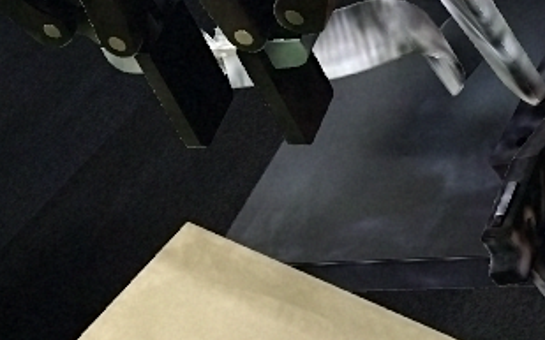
The photo places the spot at [302, 247] at a depth of 103.9 cm.
From the spot at [302, 247] to the spot at [351, 170] it is 4.7 cm.
Measured point to point, the spot at [348, 221] and the spot at [489, 205] are 7.9 cm apart.
The distance between the camera and the spot at [473, 280] comes out to 97.2 cm.
The estimated distance from the spot at [473, 280] to the spot at [360, 162] is 11.0 cm.
From the viewpoint of this photo, the spot at [360, 162] is 106.0 cm away.
Measured from the camera, the spot at [489, 205] is 97.9 cm away.
